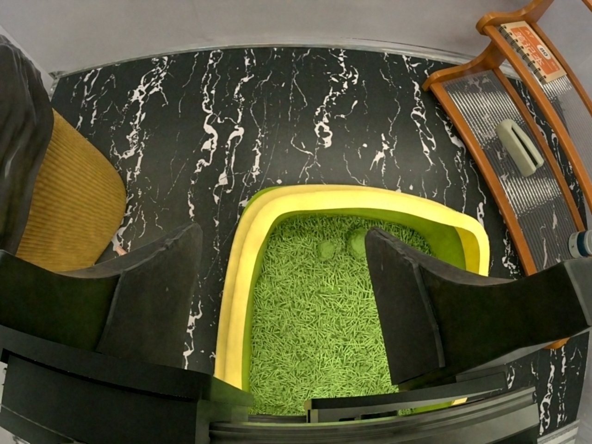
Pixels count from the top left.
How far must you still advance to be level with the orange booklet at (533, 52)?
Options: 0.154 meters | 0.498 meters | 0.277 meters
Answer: 0.277 meters
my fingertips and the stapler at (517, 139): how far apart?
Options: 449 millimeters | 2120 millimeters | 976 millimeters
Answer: 449 millimeters
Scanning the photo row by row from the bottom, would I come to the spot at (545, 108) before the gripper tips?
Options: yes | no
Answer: no
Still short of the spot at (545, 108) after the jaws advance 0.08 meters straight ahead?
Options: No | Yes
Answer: Yes
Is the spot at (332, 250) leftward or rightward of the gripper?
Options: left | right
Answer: right
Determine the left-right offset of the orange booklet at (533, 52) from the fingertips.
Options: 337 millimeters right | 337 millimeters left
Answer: 337 millimeters right
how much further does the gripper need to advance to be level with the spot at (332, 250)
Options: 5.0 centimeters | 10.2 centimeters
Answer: 10.2 centimeters
